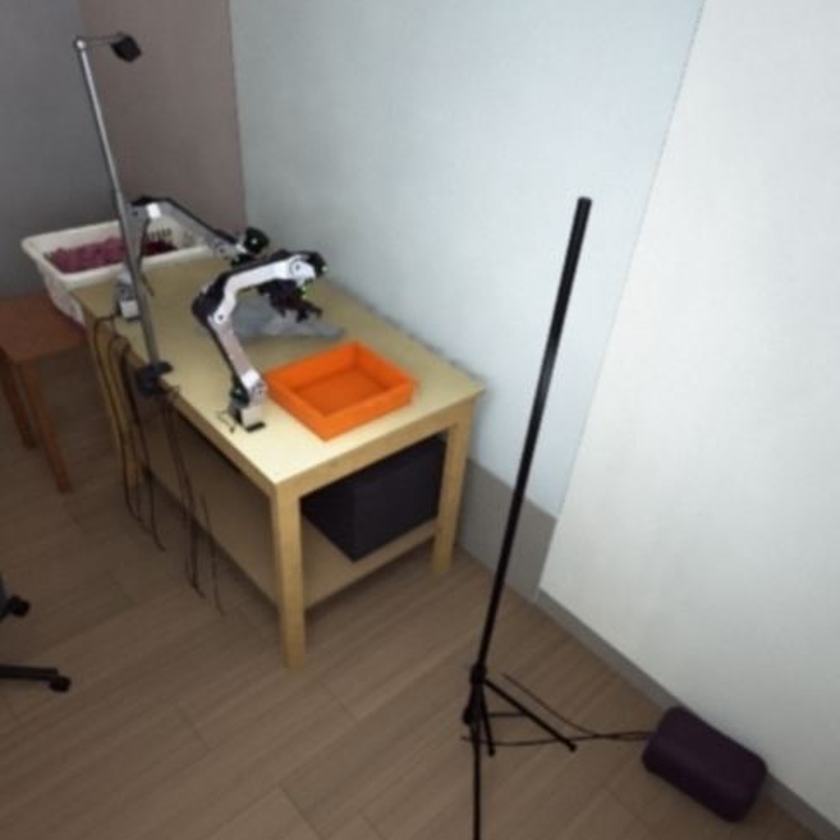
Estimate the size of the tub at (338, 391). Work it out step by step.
Physical span ≈ 36.2 cm
Edges: (284, 411), (400, 368)
Span in pixels = √((400 − 284)² + (411 − 368)²) = 124 px
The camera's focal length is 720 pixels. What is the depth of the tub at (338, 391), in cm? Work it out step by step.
Distance = focal length × physical span / span in pixels = 720 × 36.2 / 124 = 210.2 cm
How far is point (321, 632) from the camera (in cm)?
250.1
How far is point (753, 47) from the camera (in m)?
1.441
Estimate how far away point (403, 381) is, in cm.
209.8
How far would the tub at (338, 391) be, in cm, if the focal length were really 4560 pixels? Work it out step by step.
Distance = focal length × physical span / span in pixels = 4560 × 36.2 / 124 = 1331.2 cm
